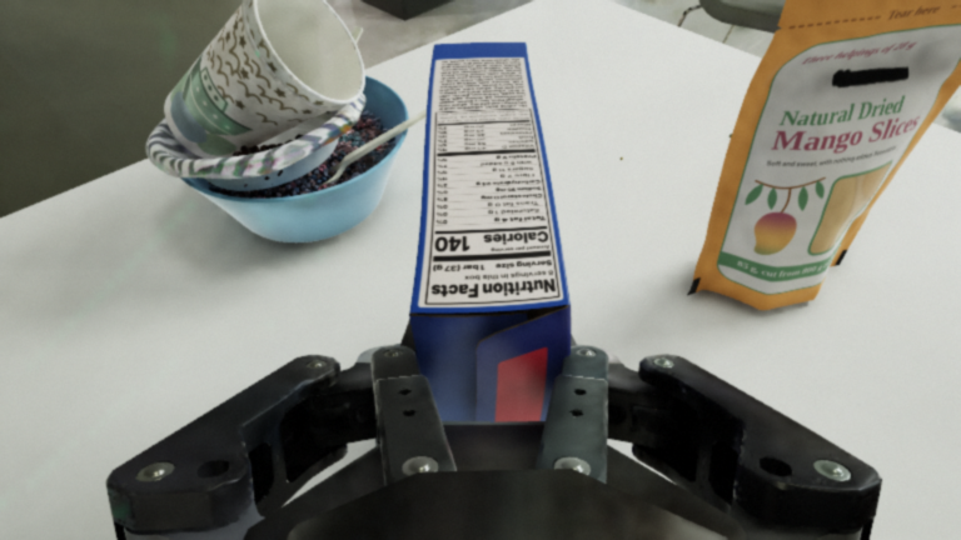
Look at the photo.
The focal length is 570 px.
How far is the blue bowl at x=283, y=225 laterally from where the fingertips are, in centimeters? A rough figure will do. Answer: The left-right offset of the blue bowl at x=283, y=225 with respect to the end effector is 14 centimeters left.
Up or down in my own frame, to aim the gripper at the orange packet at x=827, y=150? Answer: In the gripper's frame, pointing straight at the orange packet at x=827, y=150 requires the gripper to move up.
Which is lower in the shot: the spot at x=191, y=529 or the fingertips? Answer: In the shot, the spot at x=191, y=529 appears lower than the fingertips.
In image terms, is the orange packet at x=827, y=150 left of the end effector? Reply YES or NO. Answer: NO
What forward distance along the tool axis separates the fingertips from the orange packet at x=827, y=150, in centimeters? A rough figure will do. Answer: In the gripper's forward direction, the gap from the tips to the orange packet at x=827, y=150 measures 13 centimeters.
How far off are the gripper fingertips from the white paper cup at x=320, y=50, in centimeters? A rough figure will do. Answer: From the end effector fingertips to the white paper cup at x=320, y=50 it is 30 centimeters.
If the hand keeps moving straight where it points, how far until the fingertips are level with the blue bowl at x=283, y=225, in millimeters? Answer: Depth-wise, along the approach, the blue bowl at x=283, y=225 lies in front of the fingers by 214 millimeters.
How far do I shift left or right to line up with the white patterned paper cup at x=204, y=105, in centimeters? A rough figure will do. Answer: Seen from the wrist camera, the white patterned paper cup at x=204, y=105 is offset from the fingertips by 18 centimeters left.
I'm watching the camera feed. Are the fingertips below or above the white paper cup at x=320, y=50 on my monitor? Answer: In the image, the fingertips are below the white paper cup at x=320, y=50.
